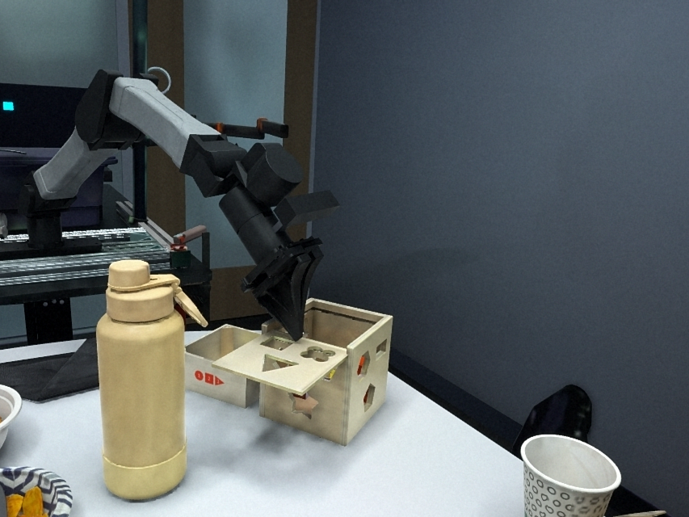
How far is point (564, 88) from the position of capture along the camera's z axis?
1.767 meters

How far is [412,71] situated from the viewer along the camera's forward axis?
2350mm

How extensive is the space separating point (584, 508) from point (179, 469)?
422 mm

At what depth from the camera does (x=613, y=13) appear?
161.5 cm

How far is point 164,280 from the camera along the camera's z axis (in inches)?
22.45

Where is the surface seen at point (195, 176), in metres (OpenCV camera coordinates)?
(-0.196, -0.108, 0.708)

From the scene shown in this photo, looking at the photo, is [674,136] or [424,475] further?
[674,136]

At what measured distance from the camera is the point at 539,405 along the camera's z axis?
188.8 centimetres

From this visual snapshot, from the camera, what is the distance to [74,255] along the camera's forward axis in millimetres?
1028

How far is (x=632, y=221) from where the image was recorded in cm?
162.9

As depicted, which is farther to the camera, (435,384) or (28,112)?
(435,384)

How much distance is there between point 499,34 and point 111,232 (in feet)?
4.922

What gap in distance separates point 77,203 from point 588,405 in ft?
5.318

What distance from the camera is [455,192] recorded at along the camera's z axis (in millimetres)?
2209

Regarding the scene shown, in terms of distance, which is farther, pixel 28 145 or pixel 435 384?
pixel 435 384

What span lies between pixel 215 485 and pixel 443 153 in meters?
1.845

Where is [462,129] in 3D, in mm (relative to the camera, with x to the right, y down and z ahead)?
(459, -503, 2144)
